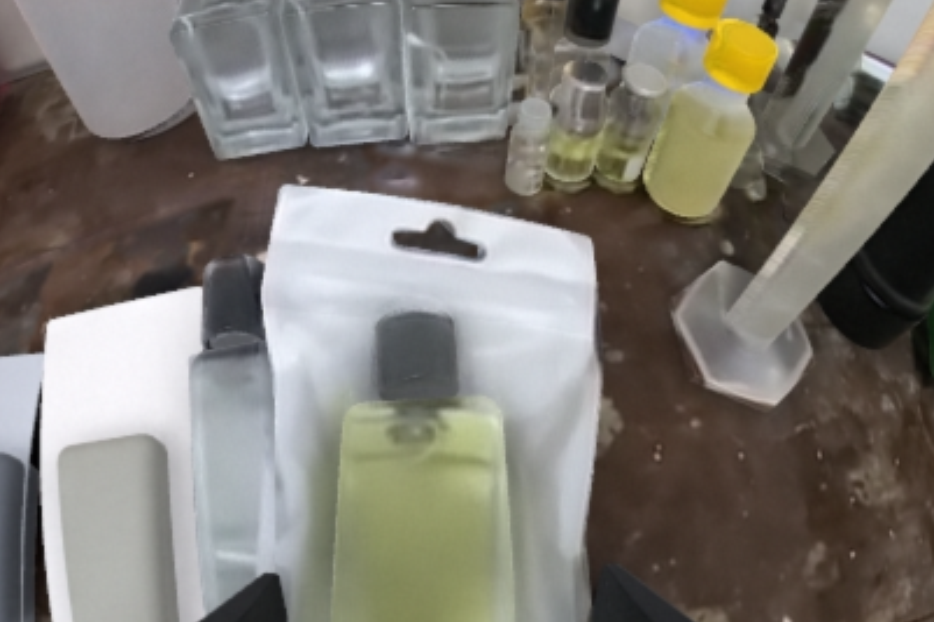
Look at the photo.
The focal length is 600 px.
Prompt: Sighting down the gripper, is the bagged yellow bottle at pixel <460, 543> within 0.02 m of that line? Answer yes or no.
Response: yes

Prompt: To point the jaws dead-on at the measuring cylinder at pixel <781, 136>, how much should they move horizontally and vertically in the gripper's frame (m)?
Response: The offset is 0.138 m to the right and 0.094 m up.

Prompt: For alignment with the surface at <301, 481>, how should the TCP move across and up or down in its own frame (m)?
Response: You'd go 0.030 m to the left and 0.012 m up.

